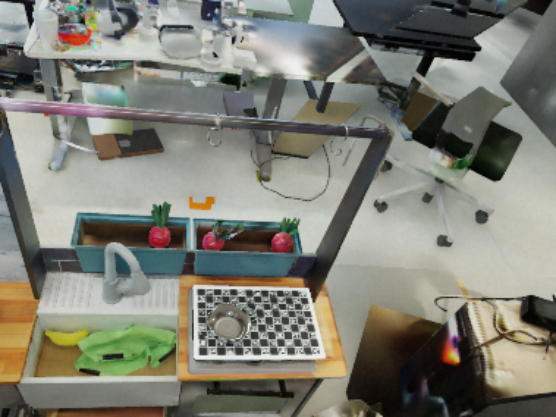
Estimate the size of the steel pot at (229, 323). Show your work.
Actual span ≈ 10.0 cm
Edges: (207, 317), (249, 328)
Span in the image = √((249 - 207)² + (328 - 317)²) = 43 px
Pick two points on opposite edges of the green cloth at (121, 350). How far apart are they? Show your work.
Actual span ≈ 24.3 cm
Edges: (73, 362), (175, 338)
Span in the image = √((175 - 73)² + (362 - 338)²) = 105 px
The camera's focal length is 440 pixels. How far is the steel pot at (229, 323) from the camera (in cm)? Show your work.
Depth = focal length × actual span / span in the image = 440 × 10.0 / 43 = 102.3 cm
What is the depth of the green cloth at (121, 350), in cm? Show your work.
Depth = focal length × actual span / span in the image = 440 × 24.3 / 105 = 101.8 cm
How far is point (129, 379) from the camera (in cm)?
95.1
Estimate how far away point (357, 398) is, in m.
1.592
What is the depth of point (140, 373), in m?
1.033
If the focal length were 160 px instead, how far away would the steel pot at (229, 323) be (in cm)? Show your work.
Depth = focal length × actual span / span in the image = 160 × 10.0 / 43 = 37.2 cm
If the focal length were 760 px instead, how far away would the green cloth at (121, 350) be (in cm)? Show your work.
Depth = focal length × actual span / span in the image = 760 × 24.3 / 105 = 175.9 cm
